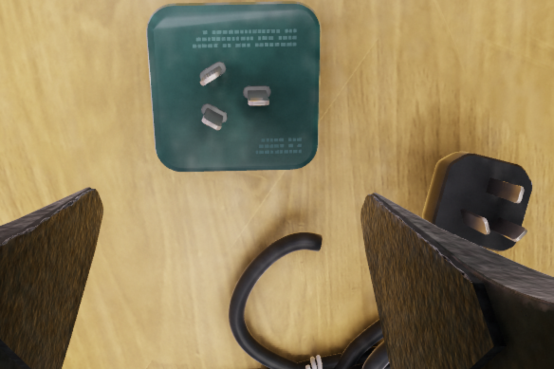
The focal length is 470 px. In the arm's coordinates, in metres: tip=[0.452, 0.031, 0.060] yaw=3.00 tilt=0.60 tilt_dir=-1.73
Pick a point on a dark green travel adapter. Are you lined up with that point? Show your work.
Dark green travel adapter: pixel (237, 54)
Spot straight below the gripper: (231, 159)
Gap right in the picture ≈ 0.001 m
Gap up in the picture ≈ 0.035 m
Picture right, in the arm's axes = (cos(yaw), sin(yaw)) = (cos(3.00), sin(3.00)) = (-0.990, 0.141)
Picture up, in the arm's axes = (-sin(yaw), cos(yaw)) = (-0.141, -0.990)
Move = gap right × picture right + gap up × picture up = 0.001 × (-0.990, 0.141) + 0.035 × (-0.141, -0.990) = (-0.006, -0.035) m
Target = tip + move = (0.452, 0.031) + (-0.006, -0.035) = (0.446, -0.004) m
Length of the move = √((-0.006)² + (-0.035)²) = 0.036 m
Lined up (within 0.02 m)? 0.036 ≥ 0.02, so no
